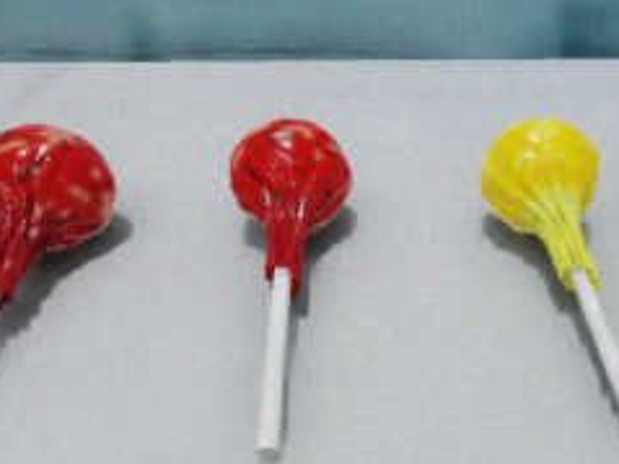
Range to point (519, 193)?
(A) 12 cm
(B) 18 cm
(C) 7 cm
(D) 5 cm
(A)
Is point (441, 94) further back in the scene than point (576, 154)?
(A) Yes
(B) No
(A)
What's the camera depth reading for the yellow round lollipop at (521, 190)?
(A) 12 cm
(B) 23 cm
(A)
